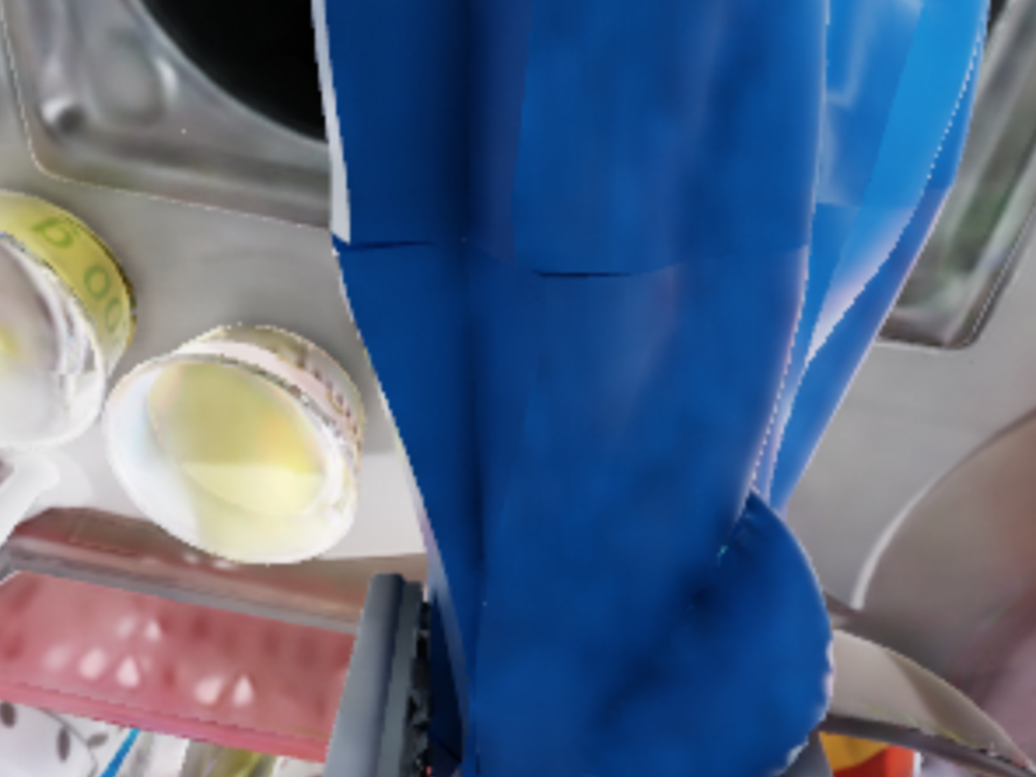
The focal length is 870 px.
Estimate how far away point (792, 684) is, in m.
0.083
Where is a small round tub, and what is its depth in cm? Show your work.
Position in the image: (257, 428)
Endpoints: (105, 444), (359, 444)
Apparent span = 359 - 105 = 254 px
Actual span ≈ 11.3 cm
Depth = focal length · actual span / apparent span = 870 · 11.3 / 254 = 38.7 cm
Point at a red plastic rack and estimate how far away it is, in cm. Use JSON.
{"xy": [141, 666], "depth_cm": 38.3}
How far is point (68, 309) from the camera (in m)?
0.388
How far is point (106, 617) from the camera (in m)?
0.406
